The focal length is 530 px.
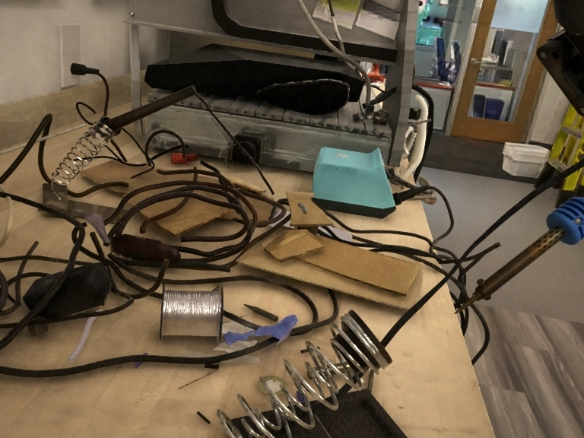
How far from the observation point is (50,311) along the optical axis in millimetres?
490

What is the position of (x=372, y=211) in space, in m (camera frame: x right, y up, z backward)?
(0.134, 0.012, -0.869)

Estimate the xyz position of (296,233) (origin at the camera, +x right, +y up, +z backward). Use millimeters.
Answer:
(6, -18, -683)

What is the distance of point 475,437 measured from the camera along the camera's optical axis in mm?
433

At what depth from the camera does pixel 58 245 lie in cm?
63.9

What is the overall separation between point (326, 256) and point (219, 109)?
460mm

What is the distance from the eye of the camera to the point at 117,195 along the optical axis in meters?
0.816

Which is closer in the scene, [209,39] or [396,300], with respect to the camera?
[396,300]

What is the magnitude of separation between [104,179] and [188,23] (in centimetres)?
46.9

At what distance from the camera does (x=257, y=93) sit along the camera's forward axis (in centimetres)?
102.8

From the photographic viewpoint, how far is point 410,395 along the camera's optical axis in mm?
471

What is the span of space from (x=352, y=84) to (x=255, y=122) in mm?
222

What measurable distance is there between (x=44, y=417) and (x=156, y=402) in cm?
8.1

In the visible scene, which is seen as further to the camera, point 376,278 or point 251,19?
point 251,19

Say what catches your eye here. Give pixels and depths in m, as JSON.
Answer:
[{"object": "black case", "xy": [257, 75], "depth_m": 1.032}, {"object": "solder wire spool", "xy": [179, 319], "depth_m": 0.474}, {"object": "blue soldering iron", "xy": [570, 232], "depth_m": 0.345}, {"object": "iron stand", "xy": [76, 209], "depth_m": 0.736}, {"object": "soldering iron holder", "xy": [364, 411], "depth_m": 0.427}]

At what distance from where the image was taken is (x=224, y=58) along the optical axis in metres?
1.058

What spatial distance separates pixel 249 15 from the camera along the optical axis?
1117 millimetres

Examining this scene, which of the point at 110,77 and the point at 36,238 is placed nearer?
the point at 36,238
